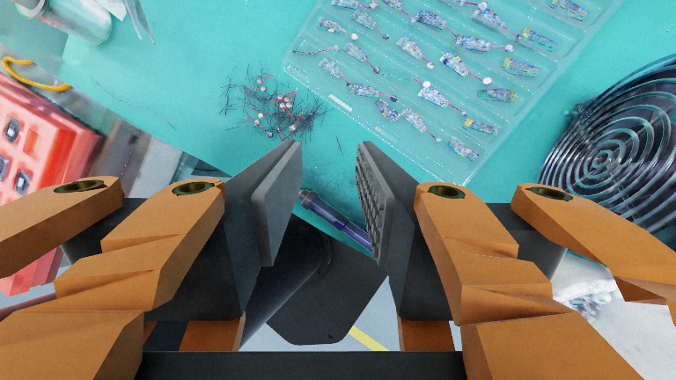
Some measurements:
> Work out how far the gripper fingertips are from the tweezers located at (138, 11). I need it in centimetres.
22.8 cm
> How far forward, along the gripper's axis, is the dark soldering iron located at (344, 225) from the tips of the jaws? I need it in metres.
0.083 m
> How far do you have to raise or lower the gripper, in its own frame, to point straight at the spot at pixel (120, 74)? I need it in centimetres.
Up 5.7 cm
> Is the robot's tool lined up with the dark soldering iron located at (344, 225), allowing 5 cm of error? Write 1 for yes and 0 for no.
0
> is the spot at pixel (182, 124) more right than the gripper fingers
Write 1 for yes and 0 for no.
0
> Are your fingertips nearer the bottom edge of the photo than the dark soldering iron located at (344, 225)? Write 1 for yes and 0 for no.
0
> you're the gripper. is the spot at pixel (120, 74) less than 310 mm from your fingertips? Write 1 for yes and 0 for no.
0
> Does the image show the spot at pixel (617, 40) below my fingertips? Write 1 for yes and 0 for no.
0
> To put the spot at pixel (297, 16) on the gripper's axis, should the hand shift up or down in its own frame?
Up
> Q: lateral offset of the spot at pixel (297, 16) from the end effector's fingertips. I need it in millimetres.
Left 38 mm
